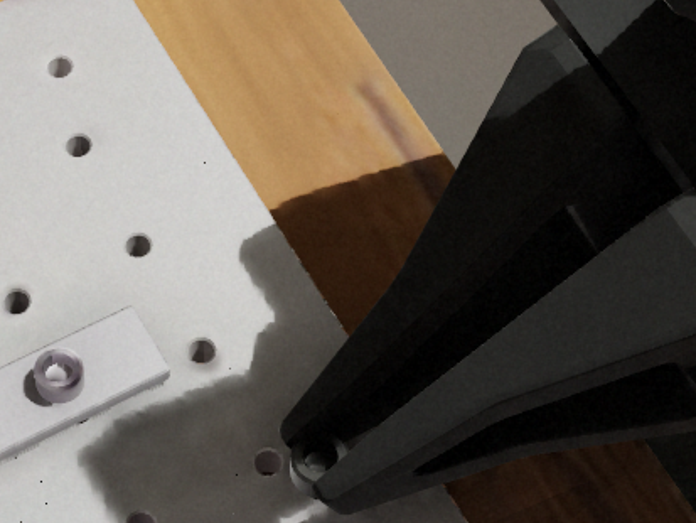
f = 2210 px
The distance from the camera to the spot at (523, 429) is 36.4 centimeters.
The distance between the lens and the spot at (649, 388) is 36.9 centimeters.
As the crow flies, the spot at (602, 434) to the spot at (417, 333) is 3.9 centimeters.
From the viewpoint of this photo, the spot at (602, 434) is 36.6 centimeters away.
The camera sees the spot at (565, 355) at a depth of 33.0 centimeters.
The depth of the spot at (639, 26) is 33.4 centimeters.
